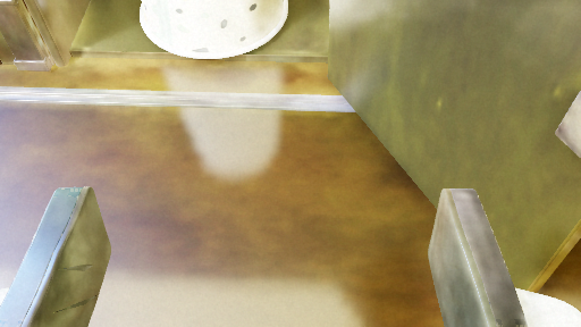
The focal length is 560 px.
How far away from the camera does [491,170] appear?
0.674 ft

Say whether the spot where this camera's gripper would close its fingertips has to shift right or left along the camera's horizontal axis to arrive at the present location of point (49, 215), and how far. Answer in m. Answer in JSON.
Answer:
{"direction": "left", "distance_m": 0.043}

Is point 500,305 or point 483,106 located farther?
point 483,106

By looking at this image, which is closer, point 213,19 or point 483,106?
point 483,106

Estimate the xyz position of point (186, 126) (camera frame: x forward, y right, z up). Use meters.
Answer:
(0.297, -0.055, 0.019)

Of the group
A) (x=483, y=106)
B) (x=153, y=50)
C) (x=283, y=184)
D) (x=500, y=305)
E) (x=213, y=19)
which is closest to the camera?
(x=500, y=305)

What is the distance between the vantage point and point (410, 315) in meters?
0.232

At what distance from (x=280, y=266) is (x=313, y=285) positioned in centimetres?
1.7

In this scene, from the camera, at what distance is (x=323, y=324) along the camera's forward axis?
0.758 ft

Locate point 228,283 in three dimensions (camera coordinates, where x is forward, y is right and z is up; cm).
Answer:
(24.3, -2.7, -5.2)

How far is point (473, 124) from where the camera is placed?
0.204m

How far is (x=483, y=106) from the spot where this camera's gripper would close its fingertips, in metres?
0.100

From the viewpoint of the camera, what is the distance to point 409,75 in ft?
0.756

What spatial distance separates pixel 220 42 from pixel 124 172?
8.8 cm

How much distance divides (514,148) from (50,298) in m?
0.151

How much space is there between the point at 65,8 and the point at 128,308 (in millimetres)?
179

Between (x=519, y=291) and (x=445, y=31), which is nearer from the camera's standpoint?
(x=519, y=291)

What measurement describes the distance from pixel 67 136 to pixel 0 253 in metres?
0.070

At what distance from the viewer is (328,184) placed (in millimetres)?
272

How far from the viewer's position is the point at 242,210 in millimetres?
265

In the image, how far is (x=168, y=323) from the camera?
9.17 inches

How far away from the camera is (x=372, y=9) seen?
0.235m

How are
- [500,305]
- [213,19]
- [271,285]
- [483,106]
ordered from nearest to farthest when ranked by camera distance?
[500,305]
[483,106]
[271,285]
[213,19]

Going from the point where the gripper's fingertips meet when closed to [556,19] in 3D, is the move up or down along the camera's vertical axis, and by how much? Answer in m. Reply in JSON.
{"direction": "up", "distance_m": 0.046}

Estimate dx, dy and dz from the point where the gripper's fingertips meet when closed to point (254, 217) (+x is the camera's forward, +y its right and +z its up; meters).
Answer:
(0.132, -0.012, -0.018)

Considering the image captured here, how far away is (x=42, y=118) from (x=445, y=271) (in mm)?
256

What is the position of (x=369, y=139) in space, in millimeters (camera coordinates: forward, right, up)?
(288, 41, 13)
